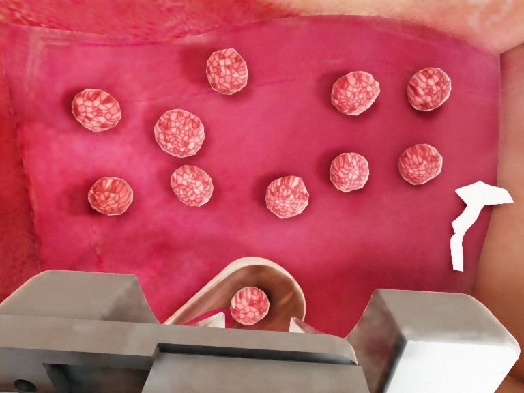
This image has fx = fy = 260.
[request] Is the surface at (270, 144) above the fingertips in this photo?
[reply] yes
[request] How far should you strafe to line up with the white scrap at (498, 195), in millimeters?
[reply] right by 179 mm
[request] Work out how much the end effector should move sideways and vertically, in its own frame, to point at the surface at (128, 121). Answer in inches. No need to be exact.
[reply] left by 4 in, then up by 4 in
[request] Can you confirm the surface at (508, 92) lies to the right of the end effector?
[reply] yes
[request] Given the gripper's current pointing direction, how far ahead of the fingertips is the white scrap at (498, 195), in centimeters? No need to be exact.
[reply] 8 cm
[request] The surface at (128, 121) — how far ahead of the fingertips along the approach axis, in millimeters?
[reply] 72 mm
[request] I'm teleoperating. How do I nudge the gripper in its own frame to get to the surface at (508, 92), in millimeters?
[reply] right by 194 mm, then up by 117 mm, then forward by 124 mm
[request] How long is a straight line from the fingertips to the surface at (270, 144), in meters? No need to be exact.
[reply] 0.11 m
